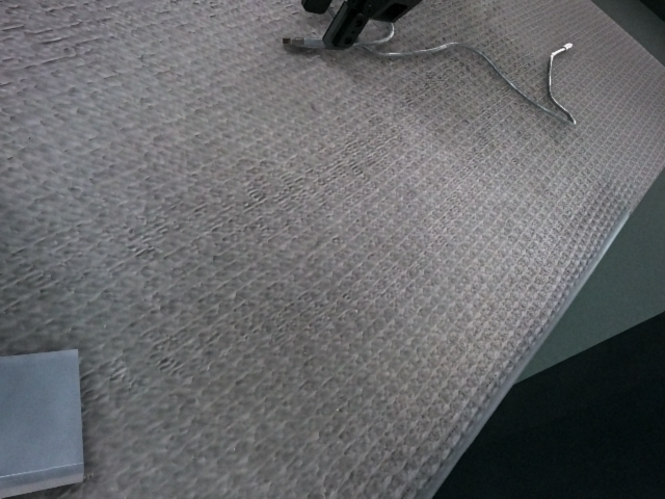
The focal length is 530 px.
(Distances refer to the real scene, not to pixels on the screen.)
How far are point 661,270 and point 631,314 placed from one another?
309mm

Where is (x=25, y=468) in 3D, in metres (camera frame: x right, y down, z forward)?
(-0.110, 0.078, 0.191)

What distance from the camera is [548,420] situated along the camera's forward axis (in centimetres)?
56.5

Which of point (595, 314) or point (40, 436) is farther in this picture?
point (595, 314)

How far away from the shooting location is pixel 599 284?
5.420ft

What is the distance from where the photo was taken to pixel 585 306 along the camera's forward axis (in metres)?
1.573

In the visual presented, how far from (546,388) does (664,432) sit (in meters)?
0.176

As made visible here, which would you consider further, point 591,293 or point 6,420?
point 591,293

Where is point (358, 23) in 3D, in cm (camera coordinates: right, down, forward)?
(2.0, -16.7, 39.5)

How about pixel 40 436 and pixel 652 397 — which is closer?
pixel 40 436

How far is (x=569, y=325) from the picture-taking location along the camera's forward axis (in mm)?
1502

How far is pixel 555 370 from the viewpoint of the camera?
68.0cm

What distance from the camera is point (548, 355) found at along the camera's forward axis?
141.0 cm

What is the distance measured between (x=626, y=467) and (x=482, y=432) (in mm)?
193

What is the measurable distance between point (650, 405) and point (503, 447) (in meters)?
0.198

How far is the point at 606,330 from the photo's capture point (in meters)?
1.554

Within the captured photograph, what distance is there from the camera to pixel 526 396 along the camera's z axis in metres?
0.682
